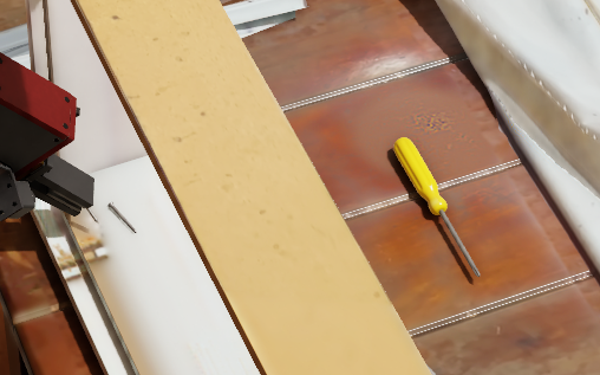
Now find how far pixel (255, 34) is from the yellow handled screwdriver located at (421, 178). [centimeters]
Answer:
Approximately 23 centimetres.
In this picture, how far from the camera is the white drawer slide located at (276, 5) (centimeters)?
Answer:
Approximately 188 centimetres.
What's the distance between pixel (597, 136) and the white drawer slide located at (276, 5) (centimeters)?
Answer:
Approximately 33 centimetres.
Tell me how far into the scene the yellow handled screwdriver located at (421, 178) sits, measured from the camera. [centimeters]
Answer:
Approximately 177 centimetres.
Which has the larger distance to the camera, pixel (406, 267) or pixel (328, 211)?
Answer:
Pixel (406, 267).
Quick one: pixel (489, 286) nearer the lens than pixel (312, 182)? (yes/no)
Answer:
No.
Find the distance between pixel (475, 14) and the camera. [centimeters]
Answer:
Approximately 184 centimetres.
